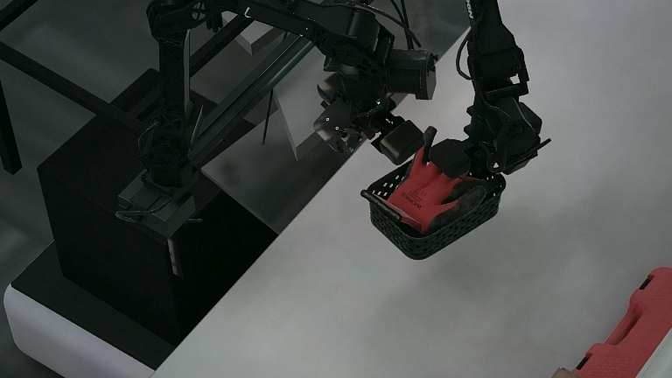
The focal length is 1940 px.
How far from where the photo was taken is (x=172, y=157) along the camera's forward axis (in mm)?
2856

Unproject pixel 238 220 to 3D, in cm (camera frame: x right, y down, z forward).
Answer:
(-17.8, 5.8, 354.6)

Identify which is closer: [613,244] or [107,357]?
[613,244]

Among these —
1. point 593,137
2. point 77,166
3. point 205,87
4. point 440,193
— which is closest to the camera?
point 440,193

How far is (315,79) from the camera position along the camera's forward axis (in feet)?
11.026

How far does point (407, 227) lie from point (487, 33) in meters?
0.351

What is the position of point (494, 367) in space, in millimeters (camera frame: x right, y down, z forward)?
(243, 274, 2968)

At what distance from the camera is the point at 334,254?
123.19 inches

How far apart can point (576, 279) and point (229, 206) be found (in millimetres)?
719

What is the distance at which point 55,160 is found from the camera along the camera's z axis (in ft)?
11.550

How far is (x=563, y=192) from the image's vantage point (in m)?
3.192

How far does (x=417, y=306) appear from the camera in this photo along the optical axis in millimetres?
3052

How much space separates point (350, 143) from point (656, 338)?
1.888ft

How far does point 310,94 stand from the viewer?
333.6cm

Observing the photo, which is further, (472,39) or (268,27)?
(268,27)

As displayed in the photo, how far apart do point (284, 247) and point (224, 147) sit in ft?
1.419

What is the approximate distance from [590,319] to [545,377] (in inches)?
5.19

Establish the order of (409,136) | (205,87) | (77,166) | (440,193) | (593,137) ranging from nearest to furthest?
(409,136) < (440,193) < (593,137) < (77,166) < (205,87)

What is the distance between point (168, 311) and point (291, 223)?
1.525ft

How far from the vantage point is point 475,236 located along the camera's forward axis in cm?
314.0

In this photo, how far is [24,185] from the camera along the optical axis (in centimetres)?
425.5

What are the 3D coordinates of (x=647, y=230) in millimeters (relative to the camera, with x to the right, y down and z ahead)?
(502, 67, 3132)

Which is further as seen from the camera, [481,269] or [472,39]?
[481,269]
